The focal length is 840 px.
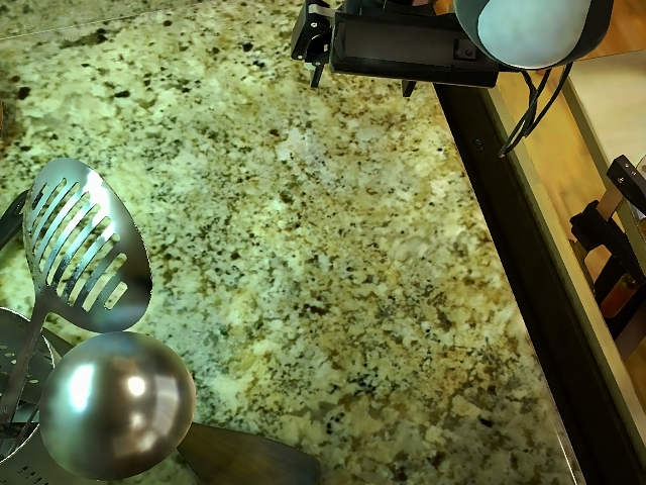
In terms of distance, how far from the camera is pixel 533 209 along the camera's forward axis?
899 mm

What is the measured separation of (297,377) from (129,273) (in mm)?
275

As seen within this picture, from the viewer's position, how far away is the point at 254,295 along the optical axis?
77.2 cm

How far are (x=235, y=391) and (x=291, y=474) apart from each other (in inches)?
3.65

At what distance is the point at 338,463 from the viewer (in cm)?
69.6

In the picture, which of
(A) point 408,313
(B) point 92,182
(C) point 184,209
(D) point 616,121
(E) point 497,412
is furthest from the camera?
(D) point 616,121

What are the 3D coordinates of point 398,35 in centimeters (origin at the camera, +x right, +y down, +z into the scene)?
(5.8, -15.9, 64.5)

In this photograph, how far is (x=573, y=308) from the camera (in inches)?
33.41

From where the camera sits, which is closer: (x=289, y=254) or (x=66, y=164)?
(x=66, y=164)

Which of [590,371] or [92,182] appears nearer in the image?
[92,182]

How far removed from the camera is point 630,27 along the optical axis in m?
2.136

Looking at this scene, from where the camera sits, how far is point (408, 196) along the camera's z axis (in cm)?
82.4

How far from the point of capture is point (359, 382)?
730 mm

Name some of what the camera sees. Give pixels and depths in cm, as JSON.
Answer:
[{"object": "silver slotted skimmer", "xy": [91, 320], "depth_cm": 51.4}, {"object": "silver ladle", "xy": [125, 385], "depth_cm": 46.5}]

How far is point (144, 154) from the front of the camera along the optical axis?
85.2cm

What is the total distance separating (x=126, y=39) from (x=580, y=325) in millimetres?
574

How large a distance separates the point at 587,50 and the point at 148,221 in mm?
445

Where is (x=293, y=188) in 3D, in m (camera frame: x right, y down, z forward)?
(-0.030, -0.054, 0.830)
